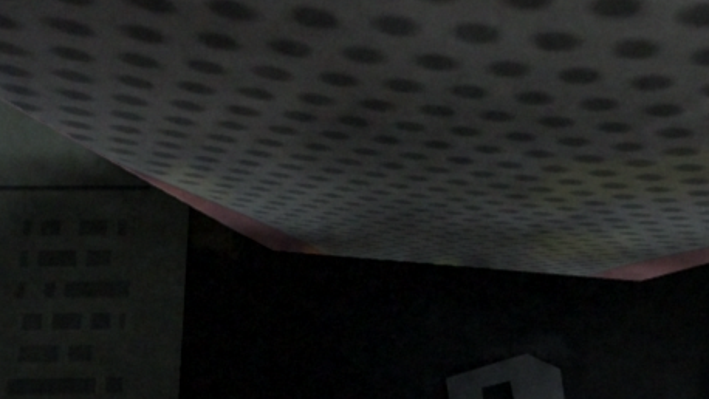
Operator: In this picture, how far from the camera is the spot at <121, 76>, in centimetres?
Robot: 4.0 cm.
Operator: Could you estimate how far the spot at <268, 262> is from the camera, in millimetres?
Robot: 142 mm.
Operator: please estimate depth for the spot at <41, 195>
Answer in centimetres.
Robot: 15.0 cm.
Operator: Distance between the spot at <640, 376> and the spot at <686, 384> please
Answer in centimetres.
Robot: 1.0 cm.
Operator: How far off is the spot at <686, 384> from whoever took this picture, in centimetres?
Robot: 12.6 cm.
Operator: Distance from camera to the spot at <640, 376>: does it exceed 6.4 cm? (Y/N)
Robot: Y.
